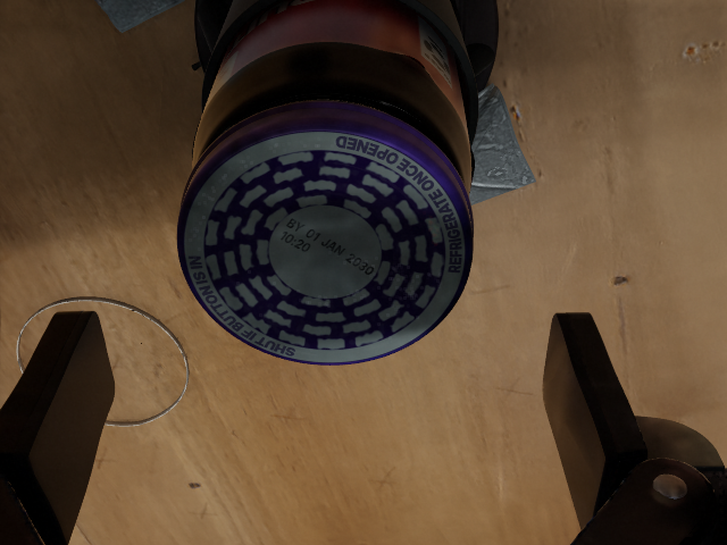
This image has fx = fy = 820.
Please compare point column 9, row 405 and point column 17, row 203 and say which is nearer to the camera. point column 9, row 405
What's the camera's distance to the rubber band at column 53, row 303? 0.362 m
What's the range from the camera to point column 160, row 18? 0.288 m
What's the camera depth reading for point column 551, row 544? 0.461 m
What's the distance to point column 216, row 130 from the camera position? 0.186 m
